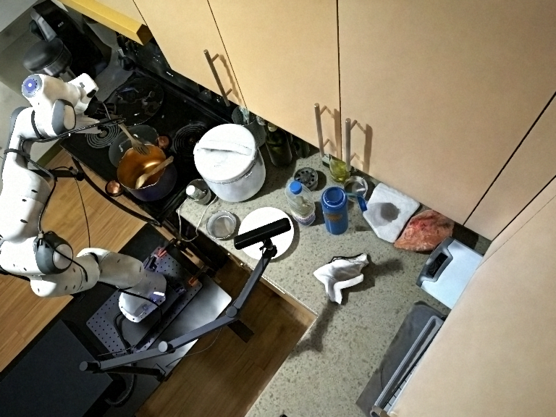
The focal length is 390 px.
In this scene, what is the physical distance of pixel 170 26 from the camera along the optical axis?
3.429 ft

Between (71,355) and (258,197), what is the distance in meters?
1.00

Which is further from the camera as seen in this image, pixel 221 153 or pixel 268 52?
pixel 221 153

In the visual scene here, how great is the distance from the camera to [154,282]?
62.78 inches

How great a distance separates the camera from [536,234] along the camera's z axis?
0.49m

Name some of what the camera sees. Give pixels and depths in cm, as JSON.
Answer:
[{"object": "white rice cooker", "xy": [237, 160], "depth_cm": 150.9}, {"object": "bottle", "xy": [273, 142], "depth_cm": 159.0}, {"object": "wooden spatula", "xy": [140, 184], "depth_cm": 173.4}, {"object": "metal bowl", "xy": [224, 223], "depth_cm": 167.4}, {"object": "wooden utensil", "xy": [136, 143], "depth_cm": 156.3}]

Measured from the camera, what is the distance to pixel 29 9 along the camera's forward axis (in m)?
2.46

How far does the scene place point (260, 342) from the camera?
2.26m

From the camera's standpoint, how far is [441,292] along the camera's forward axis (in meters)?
1.24

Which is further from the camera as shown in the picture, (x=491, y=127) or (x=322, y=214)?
(x=322, y=214)

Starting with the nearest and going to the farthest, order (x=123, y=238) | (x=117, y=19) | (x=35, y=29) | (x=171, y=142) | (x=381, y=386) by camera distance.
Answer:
(x=117, y=19) → (x=381, y=386) → (x=171, y=142) → (x=35, y=29) → (x=123, y=238)

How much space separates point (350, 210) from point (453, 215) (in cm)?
71.4

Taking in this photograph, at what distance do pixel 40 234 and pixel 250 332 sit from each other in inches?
56.81

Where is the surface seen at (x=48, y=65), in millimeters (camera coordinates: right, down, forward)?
(-1096, -684, 1843)

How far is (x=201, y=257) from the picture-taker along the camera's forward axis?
2.18m

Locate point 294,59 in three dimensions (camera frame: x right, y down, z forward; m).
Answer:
(0.034, -0.312, 0.808)

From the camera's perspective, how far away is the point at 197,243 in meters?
2.06

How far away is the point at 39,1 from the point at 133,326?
7.282 feet
